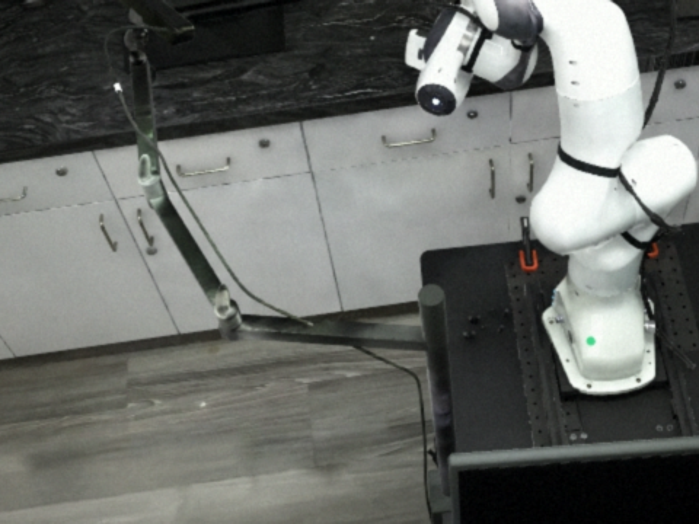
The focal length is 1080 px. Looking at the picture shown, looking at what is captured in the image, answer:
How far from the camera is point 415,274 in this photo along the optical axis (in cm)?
257.7

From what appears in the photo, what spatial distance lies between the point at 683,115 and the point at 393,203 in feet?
2.08

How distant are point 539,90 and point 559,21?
733 mm

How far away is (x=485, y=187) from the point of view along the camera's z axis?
7.623 ft

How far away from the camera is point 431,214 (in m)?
2.39

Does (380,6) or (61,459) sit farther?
(61,459)

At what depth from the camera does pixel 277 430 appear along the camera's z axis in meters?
2.63

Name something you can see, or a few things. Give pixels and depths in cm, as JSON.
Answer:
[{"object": "cabinet door", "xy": [440, 197], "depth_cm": 233.8}]

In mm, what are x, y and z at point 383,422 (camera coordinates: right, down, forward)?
(83, 391, 2614)

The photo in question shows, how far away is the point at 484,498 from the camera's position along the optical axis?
1.26m

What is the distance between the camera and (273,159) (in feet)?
7.17

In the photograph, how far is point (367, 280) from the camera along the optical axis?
2578 millimetres

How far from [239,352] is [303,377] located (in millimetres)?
186

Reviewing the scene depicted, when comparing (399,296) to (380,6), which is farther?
(399,296)

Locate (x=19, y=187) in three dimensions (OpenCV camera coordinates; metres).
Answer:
(-0.660, -0.150, 2.182)

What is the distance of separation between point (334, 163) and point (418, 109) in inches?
8.70

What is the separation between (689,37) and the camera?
2.05 metres

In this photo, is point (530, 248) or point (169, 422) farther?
point (169, 422)
